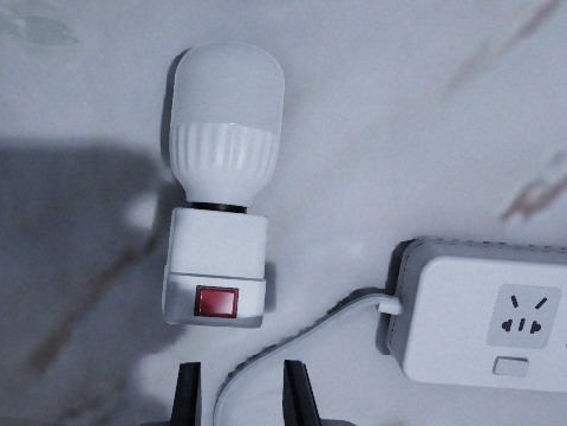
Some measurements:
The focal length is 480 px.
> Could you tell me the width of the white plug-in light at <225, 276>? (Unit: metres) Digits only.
0.041
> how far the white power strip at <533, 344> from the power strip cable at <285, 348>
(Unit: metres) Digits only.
0.128
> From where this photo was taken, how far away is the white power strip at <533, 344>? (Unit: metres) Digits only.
0.250
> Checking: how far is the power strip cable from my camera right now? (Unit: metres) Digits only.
0.279
